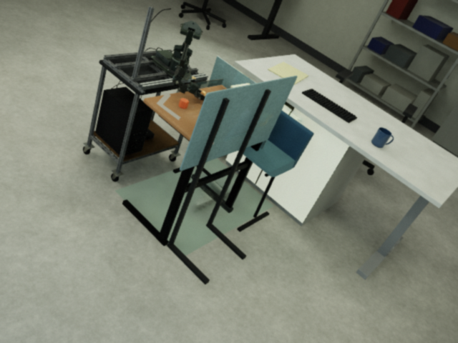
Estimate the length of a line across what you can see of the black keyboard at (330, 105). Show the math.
Real size ≈ 36.0 cm
Opposite edges: (306, 90), (354, 120)
Apparent size = √((354 − 306)² + (120 − 90)²) = 57 px
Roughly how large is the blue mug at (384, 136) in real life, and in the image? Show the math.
Real size ≈ 12.0 cm
Opposite edges: (377, 147), (388, 130)
Apparent size = √((388 − 377)² + (147 − 130)²) = 20 px
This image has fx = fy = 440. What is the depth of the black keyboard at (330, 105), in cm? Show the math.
Distance = focal length × real size / apparent size = 440 × 36.0 / 57 = 277.9 cm
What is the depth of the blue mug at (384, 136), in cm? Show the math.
Distance = focal length × real size / apparent size = 440 × 12.0 / 20 = 264.0 cm
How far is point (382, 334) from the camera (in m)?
2.406
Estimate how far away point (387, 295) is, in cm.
267.0
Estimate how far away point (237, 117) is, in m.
2.068
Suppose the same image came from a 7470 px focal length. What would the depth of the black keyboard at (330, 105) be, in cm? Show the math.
Distance = focal length × real size / apparent size = 7470 × 36.0 / 57 = 4717.9 cm
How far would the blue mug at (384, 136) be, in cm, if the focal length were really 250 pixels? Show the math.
Distance = focal length × real size / apparent size = 250 × 12.0 / 20 = 150.0 cm
